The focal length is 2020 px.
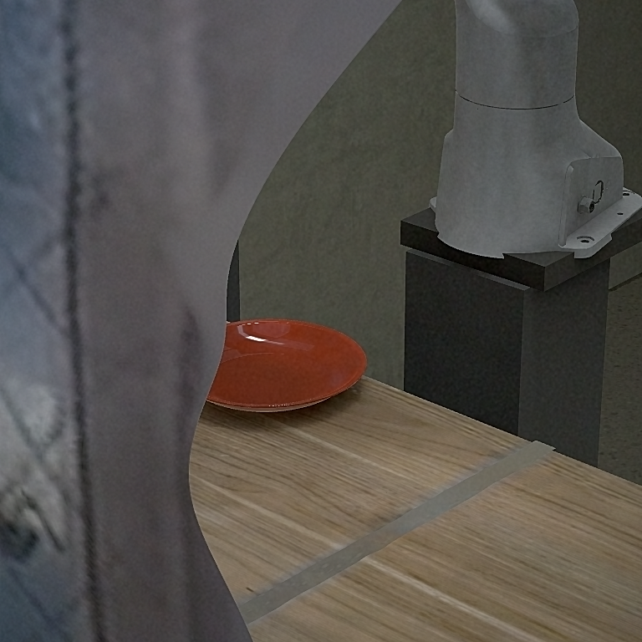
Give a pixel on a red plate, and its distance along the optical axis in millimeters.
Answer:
(248,360), 1703 millimeters

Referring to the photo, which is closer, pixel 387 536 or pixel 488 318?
pixel 387 536

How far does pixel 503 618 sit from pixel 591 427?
68.2cm

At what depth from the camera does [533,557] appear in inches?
55.99

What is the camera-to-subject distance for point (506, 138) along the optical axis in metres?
1.83

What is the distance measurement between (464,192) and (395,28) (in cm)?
145.4

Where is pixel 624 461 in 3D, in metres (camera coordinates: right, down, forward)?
(0.503, 0.233, 3.357)

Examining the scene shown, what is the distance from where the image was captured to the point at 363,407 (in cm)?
163.2

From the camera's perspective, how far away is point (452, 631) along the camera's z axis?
133.7 cm

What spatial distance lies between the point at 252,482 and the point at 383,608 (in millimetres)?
196

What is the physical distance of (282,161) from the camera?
3.16m

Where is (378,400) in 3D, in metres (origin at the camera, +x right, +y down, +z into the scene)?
(0.047, 0.065, 1.642)

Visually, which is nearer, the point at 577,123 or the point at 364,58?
the point at 577,123

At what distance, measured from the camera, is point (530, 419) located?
191.9 cm

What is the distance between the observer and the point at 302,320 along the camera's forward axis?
330.2 centimetres

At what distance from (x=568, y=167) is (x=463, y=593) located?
0.58 m

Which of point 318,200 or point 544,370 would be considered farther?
point 318,200

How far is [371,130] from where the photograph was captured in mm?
3305
